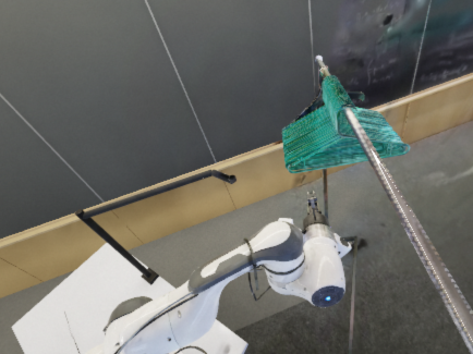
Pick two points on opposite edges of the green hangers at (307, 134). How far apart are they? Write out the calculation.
Actual span ≈ 31.4 cm
Opposite edges: (285, 162), (344, 90)
Apparent span = √((344 − 285)² + (162 − 90)²) = 93 px
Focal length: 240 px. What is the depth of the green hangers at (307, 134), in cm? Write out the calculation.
Depth = focal length × actual span / apparent span = 240 × 31.4 / 93 = 81.0 cm
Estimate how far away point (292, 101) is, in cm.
207.2
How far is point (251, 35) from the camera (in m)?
1.672
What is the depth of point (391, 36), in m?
1.989
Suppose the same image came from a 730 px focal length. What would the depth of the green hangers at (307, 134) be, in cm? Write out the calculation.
Depth = focal length × actual span / apparent span = 730 × 31.4 / 93 = 246.5 cm
